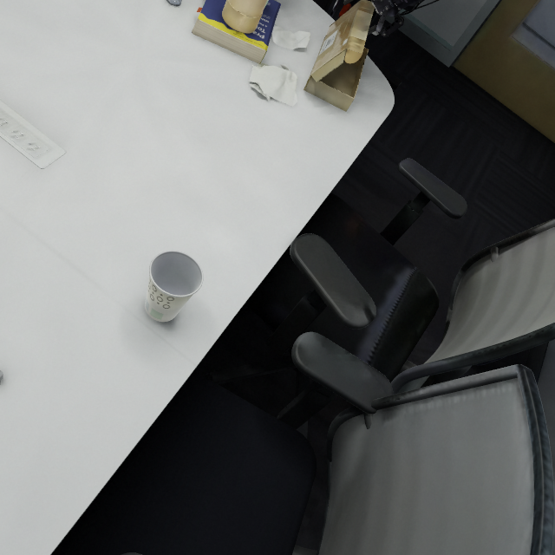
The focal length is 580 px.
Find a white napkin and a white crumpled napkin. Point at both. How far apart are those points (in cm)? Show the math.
White napkin: at (302, 36), depth ≈ 160.7 cm
White crumpled napkin: at (264, 75), depth ≈ 146.7 cm
Gap across the image ≈ 18.3 cm
Depth gap = 160.7 - 146.7 = 14.0 cm
Total distance = sqrt(gap across the image^2 + depth gap^2) = sqrt(18.3^2 + 14.0^2) = 23.0 cm
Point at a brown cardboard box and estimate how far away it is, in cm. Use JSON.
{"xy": [349, 52], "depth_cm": 140.0}
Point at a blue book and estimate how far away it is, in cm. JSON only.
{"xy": [228, 36], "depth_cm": 145.2}
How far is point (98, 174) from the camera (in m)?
1.123
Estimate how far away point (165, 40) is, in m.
1.410
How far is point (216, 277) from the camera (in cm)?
110.1
